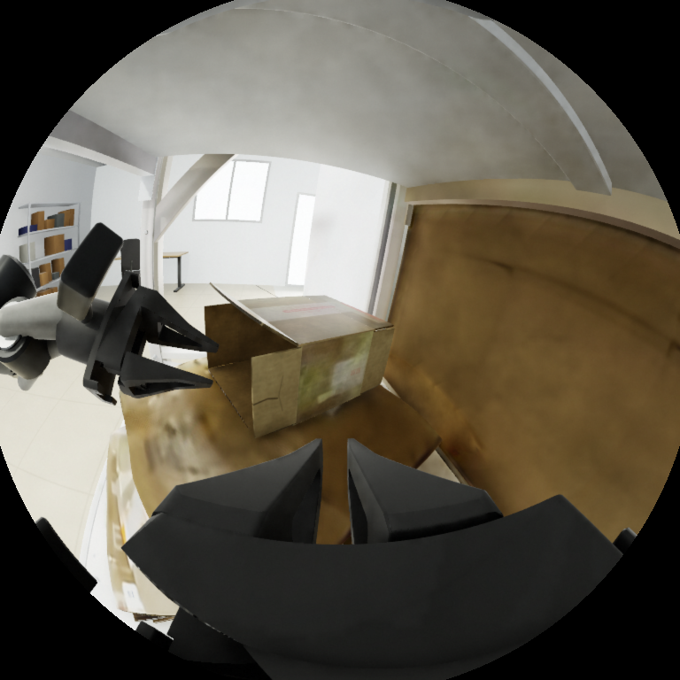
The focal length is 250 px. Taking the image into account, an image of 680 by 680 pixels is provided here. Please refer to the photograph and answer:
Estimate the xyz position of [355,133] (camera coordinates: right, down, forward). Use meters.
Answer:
(0.017, -0.227, 0.202)

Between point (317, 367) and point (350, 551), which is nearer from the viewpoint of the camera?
point (350, 551)

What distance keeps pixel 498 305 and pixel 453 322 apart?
89 millimetres

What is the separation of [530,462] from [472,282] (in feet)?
0.85

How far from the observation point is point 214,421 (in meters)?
0.21

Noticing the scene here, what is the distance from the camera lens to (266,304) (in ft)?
0.95

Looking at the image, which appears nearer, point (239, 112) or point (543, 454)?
point (239, 112)

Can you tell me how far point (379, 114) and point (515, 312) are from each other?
0.864 feet

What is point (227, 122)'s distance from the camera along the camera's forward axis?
0.570 ft

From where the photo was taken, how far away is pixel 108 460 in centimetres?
17.9

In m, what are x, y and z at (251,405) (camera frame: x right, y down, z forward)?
(-0.095, 0.069, 0.243)

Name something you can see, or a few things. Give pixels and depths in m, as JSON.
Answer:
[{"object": "brown cardboard box", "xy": [324, 349], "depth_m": 0.225}]

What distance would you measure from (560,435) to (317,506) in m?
0.27

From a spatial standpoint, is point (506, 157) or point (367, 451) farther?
point (506, 157)

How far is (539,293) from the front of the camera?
0.695 ft

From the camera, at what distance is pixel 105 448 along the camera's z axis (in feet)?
3.13

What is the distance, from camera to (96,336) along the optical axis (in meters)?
0.11

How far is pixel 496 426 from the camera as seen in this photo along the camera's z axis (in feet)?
0.87
